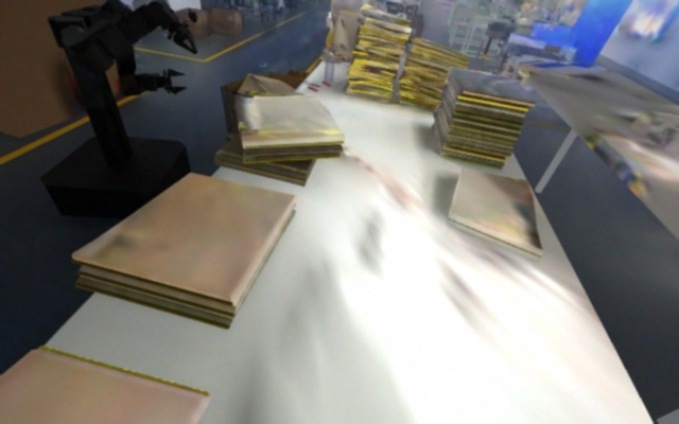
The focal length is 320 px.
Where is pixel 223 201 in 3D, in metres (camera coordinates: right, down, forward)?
(-0.337, -0.029, 0.924)

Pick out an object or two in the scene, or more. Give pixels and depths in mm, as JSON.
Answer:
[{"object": "flat beige-grey square", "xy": [514, 207], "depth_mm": 1142}]

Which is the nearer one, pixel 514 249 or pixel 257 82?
pixel 514 249

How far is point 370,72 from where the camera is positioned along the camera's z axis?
1.897 metres

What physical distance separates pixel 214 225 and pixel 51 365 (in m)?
0.409

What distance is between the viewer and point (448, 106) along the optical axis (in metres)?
1.479

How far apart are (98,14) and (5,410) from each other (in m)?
1.611

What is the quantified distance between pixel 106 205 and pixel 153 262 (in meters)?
1.382

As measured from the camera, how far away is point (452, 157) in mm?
1495

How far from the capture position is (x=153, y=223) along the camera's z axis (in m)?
0.826

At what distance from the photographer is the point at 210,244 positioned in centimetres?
79.2

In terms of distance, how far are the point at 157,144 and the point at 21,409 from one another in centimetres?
193.7

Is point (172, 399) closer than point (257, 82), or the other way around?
point (172, 399)

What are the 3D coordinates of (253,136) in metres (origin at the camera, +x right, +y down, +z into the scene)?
(-0.296, -0.259, 1.090)

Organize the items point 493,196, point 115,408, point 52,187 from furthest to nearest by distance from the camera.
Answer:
point 52,187 → point 493,196 → point 115,408

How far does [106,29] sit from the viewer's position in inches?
43.93

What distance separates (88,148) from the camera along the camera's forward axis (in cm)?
200.1

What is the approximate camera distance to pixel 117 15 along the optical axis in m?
1.559
